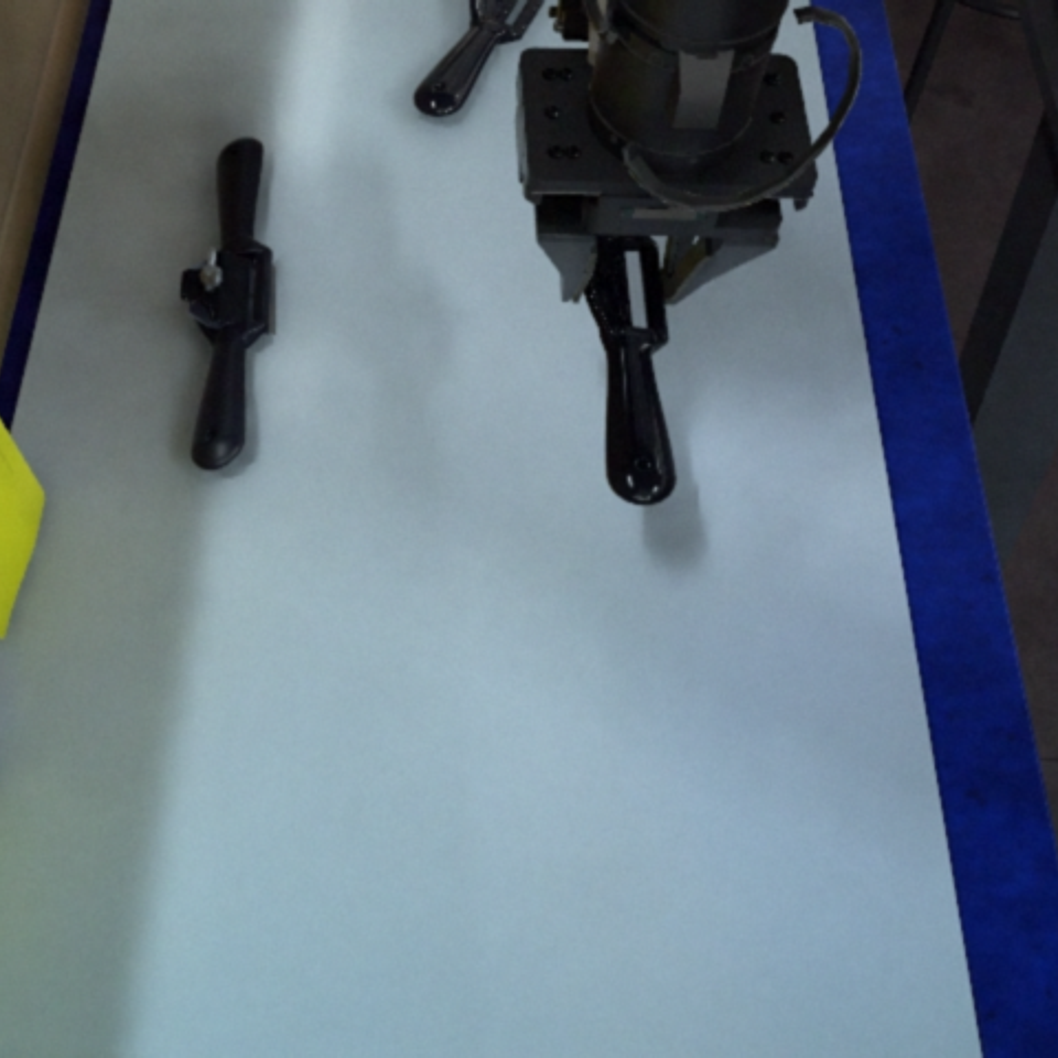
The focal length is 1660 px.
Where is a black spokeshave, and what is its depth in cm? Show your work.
Location: (232, 318)
Edge pixels: (187, 304), (275, 304)
Apparent size = 275 - 187 = 88 px
Actual size ≈ 4.1 cm
Depth = focal length × actual size / apparent size = 1660 × 4.1 / 88 = 77.3 cm
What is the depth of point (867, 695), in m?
0.637
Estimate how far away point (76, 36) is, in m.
0.909
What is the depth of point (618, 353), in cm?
65.0
